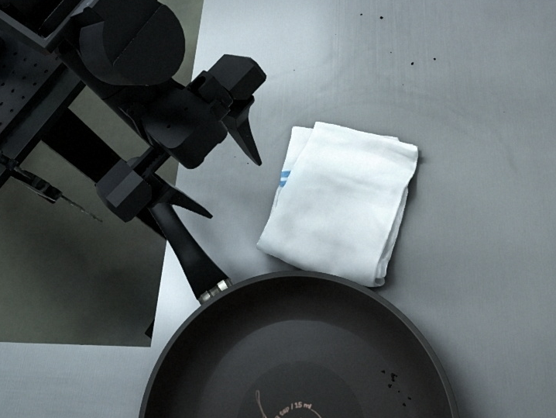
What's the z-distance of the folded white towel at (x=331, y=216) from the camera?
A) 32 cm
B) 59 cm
B
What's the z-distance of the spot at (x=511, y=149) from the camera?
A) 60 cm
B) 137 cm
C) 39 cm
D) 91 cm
A
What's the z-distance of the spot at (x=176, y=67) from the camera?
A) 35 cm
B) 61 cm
A
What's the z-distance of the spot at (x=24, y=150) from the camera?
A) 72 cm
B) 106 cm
A
